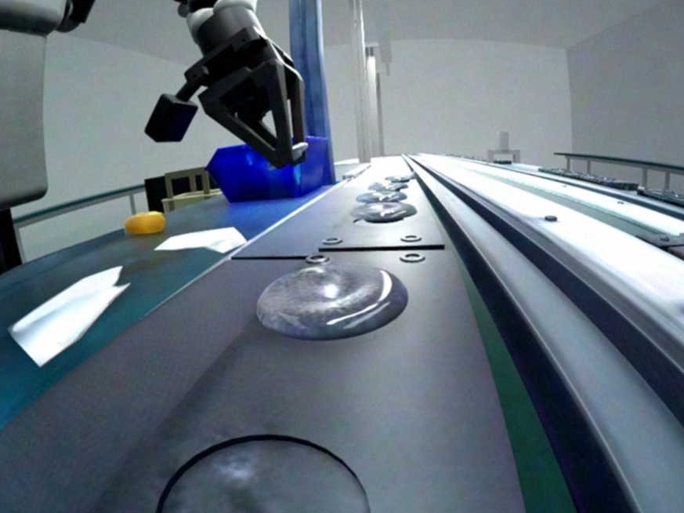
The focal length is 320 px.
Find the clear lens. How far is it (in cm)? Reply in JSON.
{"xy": [337, 304], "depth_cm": 6.9}
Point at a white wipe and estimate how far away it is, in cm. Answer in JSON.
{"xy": [233, 239], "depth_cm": 22.3}
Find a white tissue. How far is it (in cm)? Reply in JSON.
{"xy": [32, 330], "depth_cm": 8.4}
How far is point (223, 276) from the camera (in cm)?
11.9
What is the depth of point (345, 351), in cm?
6.4
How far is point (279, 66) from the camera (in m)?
0.203
